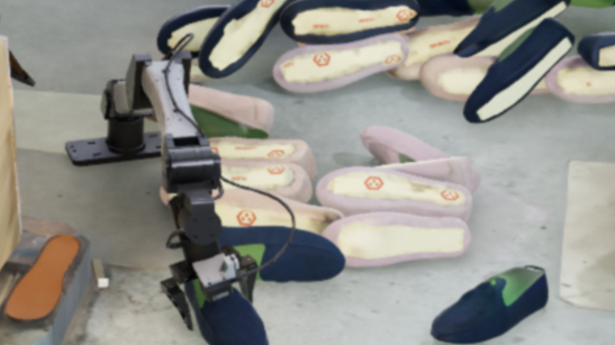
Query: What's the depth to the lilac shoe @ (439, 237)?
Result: 4.67 m
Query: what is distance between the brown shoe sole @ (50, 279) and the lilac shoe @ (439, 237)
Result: 0.65 m
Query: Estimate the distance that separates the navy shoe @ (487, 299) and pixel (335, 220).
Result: 0.33 m
